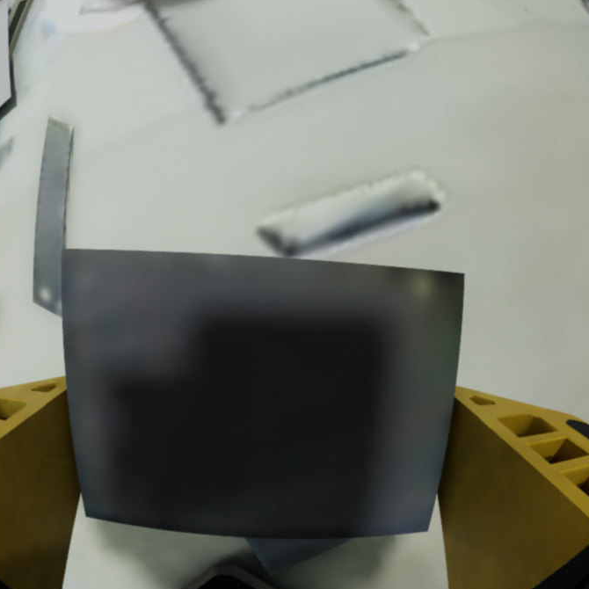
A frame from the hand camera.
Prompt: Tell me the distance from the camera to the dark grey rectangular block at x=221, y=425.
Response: About 8.2 centimetres from the camera.

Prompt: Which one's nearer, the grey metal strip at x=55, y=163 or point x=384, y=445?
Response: Point x=384, y=445, I think.

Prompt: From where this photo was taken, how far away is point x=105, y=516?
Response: Depth: 8.1 centimetres.

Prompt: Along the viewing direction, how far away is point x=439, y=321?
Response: Around 8.4 centimetres.

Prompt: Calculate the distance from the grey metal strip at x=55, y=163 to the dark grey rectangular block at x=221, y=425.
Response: Looks like 15.1 centimetres.

